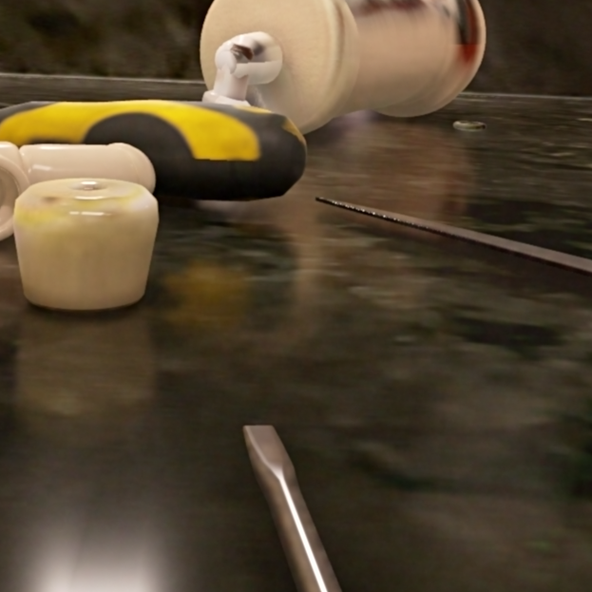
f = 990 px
Input: How far away does the small cream plastic cap at column 78, row 231 sit from the point where this was shot (millimeters)?
Output: The depth is 140mm.
Input: farther from camera: the cream cylinder at column 389, row 15 or the yellow screwdriver at column 271, row 468?
Output: The farther one is the cream cylinder.
Input: Which is at less depth: the surface at column 205, row 161 or the surface at column 70, row 424?
Output: That would be the surface at column 70, row 424.
Input: From the camera's viewpoint, is the surface at column 141, row 266 closer in than the surface at column 553, row 257? Answer yes or no.
Output: Yes.
Input: Is the surface at column 272, row 463 nearer the camera than the surface at column 259, row 421, or is it the reverse?
Output: The surface at column 272, row 463, I think.
